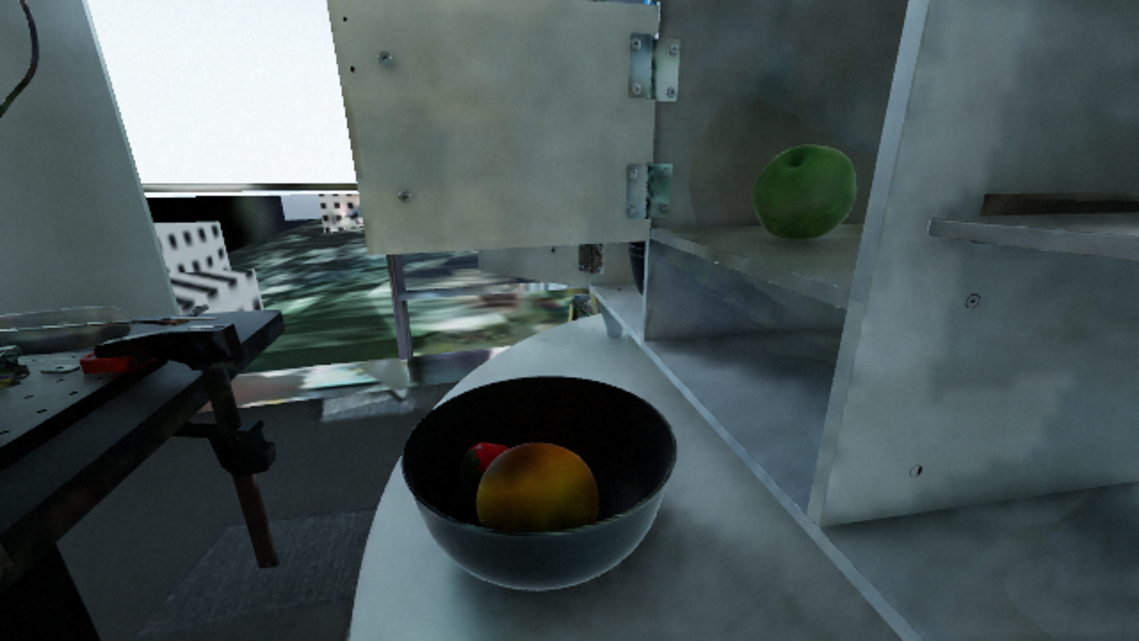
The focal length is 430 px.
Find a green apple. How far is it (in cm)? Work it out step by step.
Pixel: (787, 196)
Endpoints: (804, 144), (804, 240)
Apparent span = 240 - 144 = 96 px
True span ~ 6.4 cm
Depth = focal length * true span / apparent span = 430 * 6.4 / 96 = 28.7 cm
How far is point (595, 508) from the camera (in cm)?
26.2
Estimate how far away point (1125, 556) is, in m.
0.185
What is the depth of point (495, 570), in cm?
22.2
